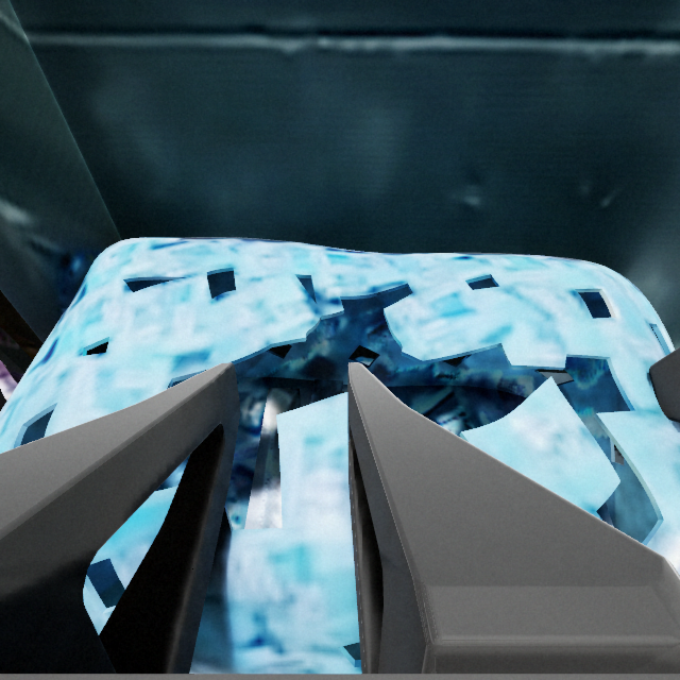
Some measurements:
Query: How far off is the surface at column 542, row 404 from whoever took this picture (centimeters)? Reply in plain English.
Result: Along the camera's viewing axis, the surface at column 542, row 404 is 12.1 centimeters out.
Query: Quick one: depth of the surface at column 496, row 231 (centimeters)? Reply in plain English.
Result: The depth of the surface at column 496, row 231 is 19.1 centimeters.
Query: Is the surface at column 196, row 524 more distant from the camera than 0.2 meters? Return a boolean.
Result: false
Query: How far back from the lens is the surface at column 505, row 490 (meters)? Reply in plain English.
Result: The estimated depth of the surface at column 505, row 490 from the camera is 0.043 meters.
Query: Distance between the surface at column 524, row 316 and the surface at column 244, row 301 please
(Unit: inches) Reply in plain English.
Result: The actual distance between the surface at column 524, row 316 and the surface at column 244, row 301 is close to 3.4 inches.
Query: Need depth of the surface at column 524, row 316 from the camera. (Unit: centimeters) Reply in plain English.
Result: Along the camera's viewing axis, the surface at column 524, row 316 is 13.8 centimeters out.
